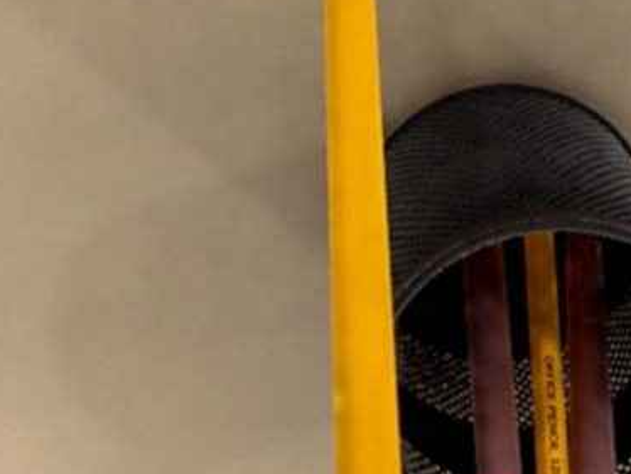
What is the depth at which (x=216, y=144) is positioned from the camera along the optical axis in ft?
1.325

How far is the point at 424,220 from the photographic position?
338mm

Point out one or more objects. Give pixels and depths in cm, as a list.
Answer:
- yellow pencil (353, 304): 18.0 cm

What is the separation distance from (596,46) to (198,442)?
0.533 ft

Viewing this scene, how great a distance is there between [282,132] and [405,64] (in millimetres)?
38

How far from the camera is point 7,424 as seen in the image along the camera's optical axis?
17.23 inches

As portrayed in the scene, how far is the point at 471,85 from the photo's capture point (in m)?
0.397

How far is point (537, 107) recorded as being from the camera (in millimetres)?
383

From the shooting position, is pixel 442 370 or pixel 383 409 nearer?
pixel 383 409

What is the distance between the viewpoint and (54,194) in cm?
41.0

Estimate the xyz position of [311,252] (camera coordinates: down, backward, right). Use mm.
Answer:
(4, -416, -1)

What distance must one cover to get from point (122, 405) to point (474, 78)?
14.0cm

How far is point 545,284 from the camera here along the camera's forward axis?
371mm

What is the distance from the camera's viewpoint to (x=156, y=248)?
416 mm

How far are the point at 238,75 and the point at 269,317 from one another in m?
0.072

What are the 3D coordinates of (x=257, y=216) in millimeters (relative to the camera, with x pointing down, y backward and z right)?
(-6, -412, -16)
